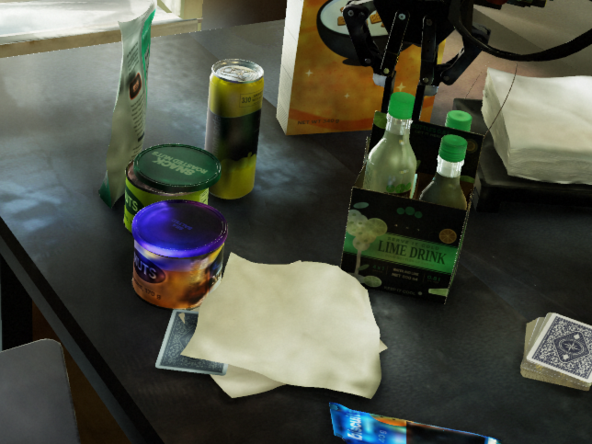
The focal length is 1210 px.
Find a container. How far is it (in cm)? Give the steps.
Position in the image: (180, 165)
Edges: (133, 168), (221, 168)
Size in pixels = 221 - 133 = 88 px
True size: about 8.9 cm
Distance = focal length * true size / size in pixels = 1210 * 8.9 / 88 = 122.4 cm
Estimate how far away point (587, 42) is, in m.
0.874
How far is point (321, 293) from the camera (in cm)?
116.2
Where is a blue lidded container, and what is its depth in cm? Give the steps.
Position in the image: (153, 283)
Edges: (133, 274), (221, 277)
Size in pixels = sqrt((221 - 133)^2 + (277 - 274)^2) = 88 px
True size: about 8.3 cm
Distance = focal length * true size / size in pixels = 1210 * 8.3 / 88 = 114.1 cm
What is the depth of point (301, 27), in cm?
138.9
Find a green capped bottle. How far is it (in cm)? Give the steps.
Position in the image: (401, 164)
Edges: (386, 192), (400, 119)
Size in pixels = sqrt((400 - 386)^2 + (192 - 119)^2) = 74 px
True size: about 7.4 cm
Distance = focal length * true size / size in pixels = 1210 * 7.4 / 74 = 121.0 cm
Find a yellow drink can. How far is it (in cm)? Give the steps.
Position in the image: (237, 115)
Edges: (227, 199), (238, 59)
Size in pixels = sqrt((238 - 227)^2 + (199 - 59)^2) = 140 px
True size: about 15.1 cm
Distance = focal length * true size / size in pixels = 1210 * 15.1 / 140 = 130.5 cm
